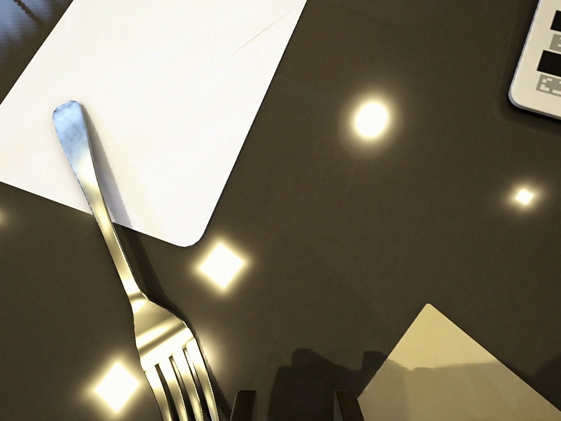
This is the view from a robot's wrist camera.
The camera's distance to the spot at [132, 2] comes out to 8.8 in.
From where the picture was taken, the silver utensil at [148, 320] is about 6.5 in away.
The distance from the camera to the spot at [41, 124] exceeds that to the spot at [157, 387] by 1.7 in.
The spot at [126, 84] lies at roughly 8.2 in from the camera.
